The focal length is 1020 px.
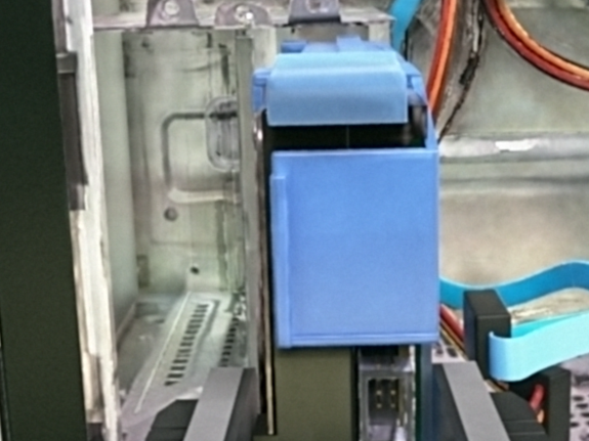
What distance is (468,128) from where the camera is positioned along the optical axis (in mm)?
404

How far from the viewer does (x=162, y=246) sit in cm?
41.9

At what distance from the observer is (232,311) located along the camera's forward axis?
0.397m

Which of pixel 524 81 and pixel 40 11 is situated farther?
pixel 524 81

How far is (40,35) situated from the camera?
0.240 metres

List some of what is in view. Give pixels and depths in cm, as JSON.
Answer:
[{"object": "disk", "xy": [350, 179], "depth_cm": 13.4}, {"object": "blue looped strip", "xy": [481, 344], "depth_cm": 22.9}]

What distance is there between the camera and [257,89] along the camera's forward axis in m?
0.164

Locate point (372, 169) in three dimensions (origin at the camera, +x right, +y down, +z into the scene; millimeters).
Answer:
(10, -7, 134)

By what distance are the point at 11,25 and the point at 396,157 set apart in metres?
0.138

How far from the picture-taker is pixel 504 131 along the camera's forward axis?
1.326ft

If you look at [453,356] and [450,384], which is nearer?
[450,384]

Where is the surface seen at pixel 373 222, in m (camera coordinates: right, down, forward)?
(0.011, 0.000, 0.135)

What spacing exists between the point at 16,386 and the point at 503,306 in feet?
0.406

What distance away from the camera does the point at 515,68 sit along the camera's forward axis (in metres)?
0.398

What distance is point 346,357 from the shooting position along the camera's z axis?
0.467 feet

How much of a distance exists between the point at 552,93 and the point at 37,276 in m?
0.231

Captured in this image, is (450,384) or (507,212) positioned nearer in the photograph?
(450,384)

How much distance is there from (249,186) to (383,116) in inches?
5.41
